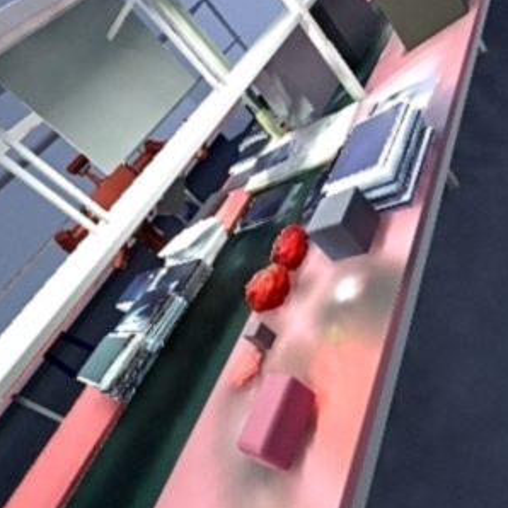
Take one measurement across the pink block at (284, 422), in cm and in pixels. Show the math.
Actual size ≈ 10.7 cm
Opposite edges: (250, 409), (303, 430)
Apparent size = √((303 − 250)² + (430 − 409)²) = 57 px
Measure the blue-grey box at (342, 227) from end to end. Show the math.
Actual size ≈ 17.8 cm
Opposite edges: (318, 248), (371, 203)
Apparent size = √((371 − 318)² + (248 − 203)²) = 70 px
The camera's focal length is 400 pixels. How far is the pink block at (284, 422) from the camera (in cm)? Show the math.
Distance = focal length × actual size / apparent size = 400 × 10.7 / 57 = 75.1 cm
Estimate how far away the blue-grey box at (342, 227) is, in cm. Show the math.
Distance = focal length × actual size / apparent size = 400 × 17.8 / 70 = 101.7 cm
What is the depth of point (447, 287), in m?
1.718
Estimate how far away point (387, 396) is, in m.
0.778
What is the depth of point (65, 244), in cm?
212.7
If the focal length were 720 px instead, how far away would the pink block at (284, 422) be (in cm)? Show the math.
Distance = focal length × actual size / apparent size = 720 × 10.7 / 57 = 135.2 cm
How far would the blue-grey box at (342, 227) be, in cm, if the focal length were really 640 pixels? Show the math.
Distance = focal length × actual size / apparent size = 640 × 17.8 / 70 = 162.7 cm
